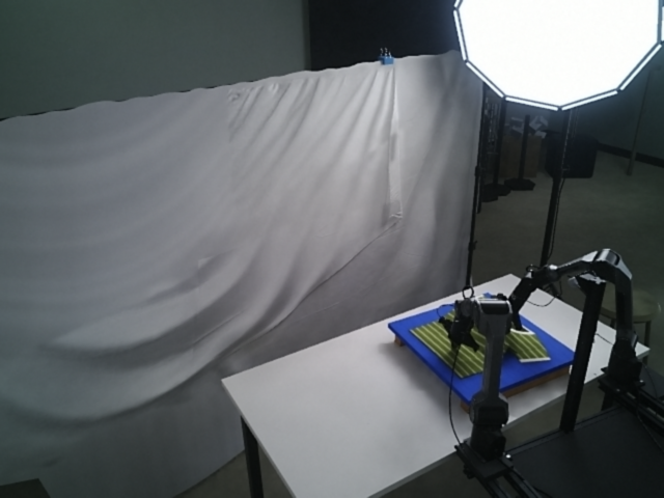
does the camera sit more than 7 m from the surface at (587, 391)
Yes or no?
no
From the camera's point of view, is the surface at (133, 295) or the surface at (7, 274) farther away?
The surface at (133, 295) is further away.
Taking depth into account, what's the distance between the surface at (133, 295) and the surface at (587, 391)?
I get 2.35 m.
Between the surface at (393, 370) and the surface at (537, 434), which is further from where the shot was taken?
The surface at (537, 434) is the farther one.
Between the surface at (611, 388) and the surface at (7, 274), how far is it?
About 1.94 m.
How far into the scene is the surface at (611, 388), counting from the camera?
Looks like 1.85 m.
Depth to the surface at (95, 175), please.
1.78 m or so.
